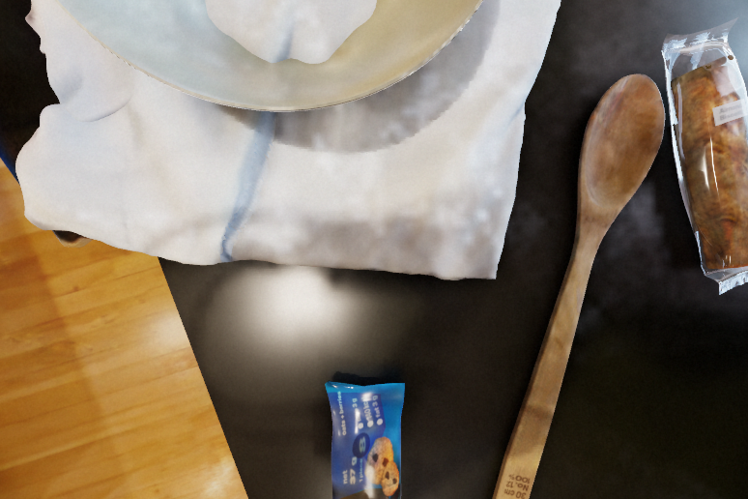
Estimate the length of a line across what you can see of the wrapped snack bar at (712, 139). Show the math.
True size ≈ 15.5 cm
Edges: (698, 31), (733, 287)
Size in the image = √((733 - 698)² + (287 - 31)²) = 258 px
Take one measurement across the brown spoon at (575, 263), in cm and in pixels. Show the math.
True size ≈ 27.0 cm
Edges: (495, 483), (645, 75)
Size in the image = √((645 - 495)² + (483 - 75)²) = 435 px
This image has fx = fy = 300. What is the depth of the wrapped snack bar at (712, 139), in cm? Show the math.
Distance = focal length × true size / size in the image = 300 × 15.5 / 258 = 18.0 cm
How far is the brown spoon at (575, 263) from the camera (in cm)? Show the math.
Distance = focal length × true size / size in the image = 300 × 27.0 / 435 = 18.6 cm
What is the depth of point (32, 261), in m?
0.869
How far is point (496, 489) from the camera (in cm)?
19.5
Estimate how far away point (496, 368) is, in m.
0.194
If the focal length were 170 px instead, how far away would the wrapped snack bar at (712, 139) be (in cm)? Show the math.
Distance = focal length × true size / size in the image = 170 × 15.5 / 258 = 10.2 cm
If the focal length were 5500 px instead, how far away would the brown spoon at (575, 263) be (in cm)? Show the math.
Distance = focal length × true size / size in the image = 5500 × 27.0 / 435 = 341.4 cm
